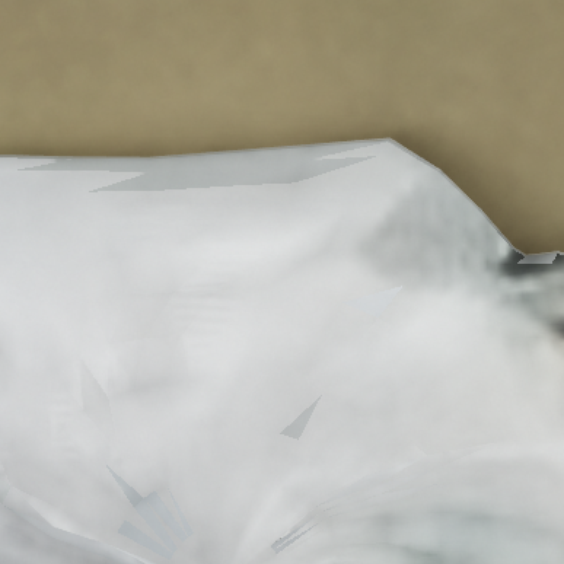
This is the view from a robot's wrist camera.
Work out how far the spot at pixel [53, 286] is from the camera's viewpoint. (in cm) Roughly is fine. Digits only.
14

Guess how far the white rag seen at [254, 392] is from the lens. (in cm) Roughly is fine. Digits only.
14

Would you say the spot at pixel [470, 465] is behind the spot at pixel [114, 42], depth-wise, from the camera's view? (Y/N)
N

